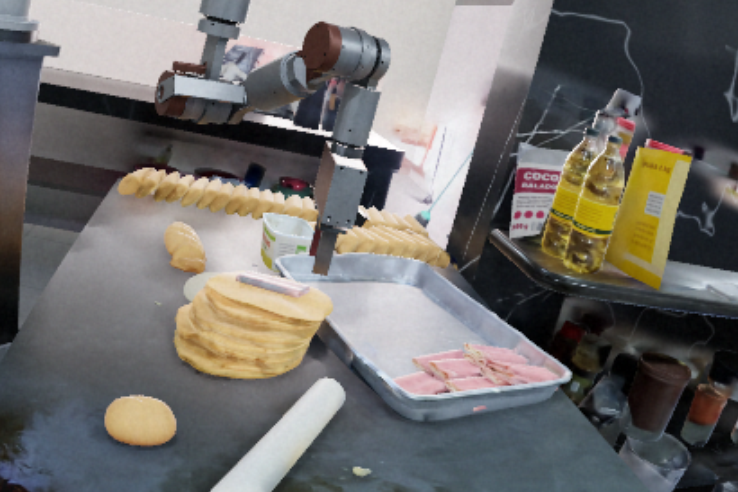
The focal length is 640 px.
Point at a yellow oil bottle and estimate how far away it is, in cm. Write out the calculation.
Pixel: (591, 247)
Opposite edges: (579, 271), (613, 148)
Size in pixels = √((613 − 579)² + (271 − 148)²) = 128 px
True size ≈ 24.5 cm
Distance from the camera = focal length × true size ÷ size in pixels = 640 × 24.5 ÷ 128 = 122.5 cm
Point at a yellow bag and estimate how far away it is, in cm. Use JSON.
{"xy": [652, 172], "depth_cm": 121.6}
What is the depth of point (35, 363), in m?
0.645
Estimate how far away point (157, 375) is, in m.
0.715
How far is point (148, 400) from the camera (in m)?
0.596
